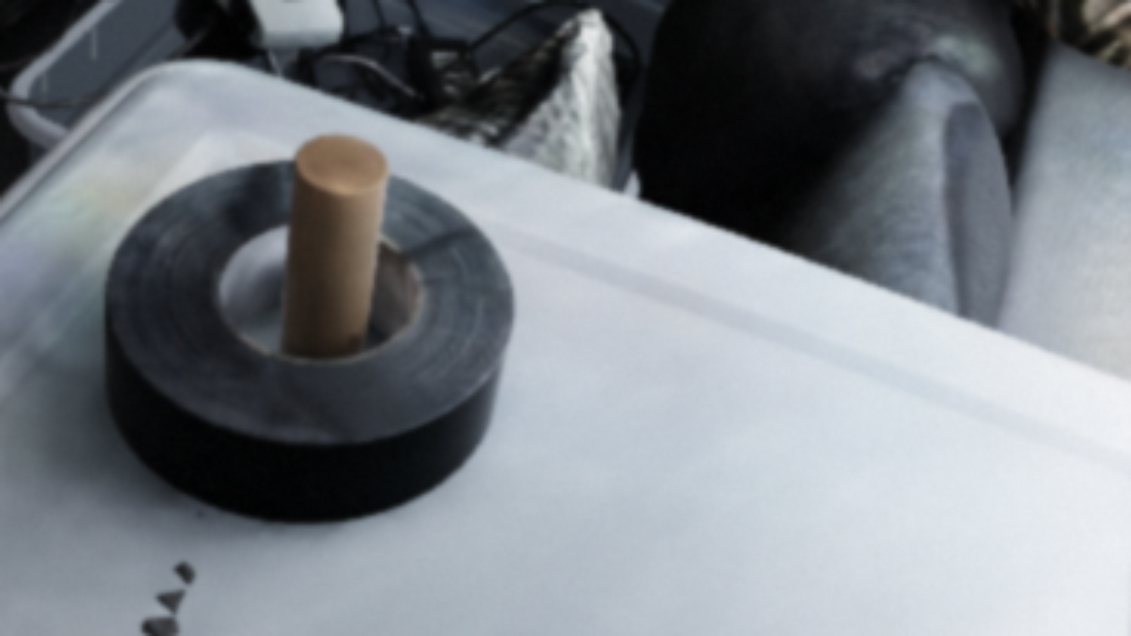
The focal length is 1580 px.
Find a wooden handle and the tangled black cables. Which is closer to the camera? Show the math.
Wooden handle: at (313, 319), depth ~ 61.1 cm
Tangled black cables: at (449, 57), depth ~ 140.2 cm
Compare the depths: 61.1 < 140.2
Answer: wooden handle
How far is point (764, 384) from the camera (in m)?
0.717
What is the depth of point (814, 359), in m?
0.736
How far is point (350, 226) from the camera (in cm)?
58.1
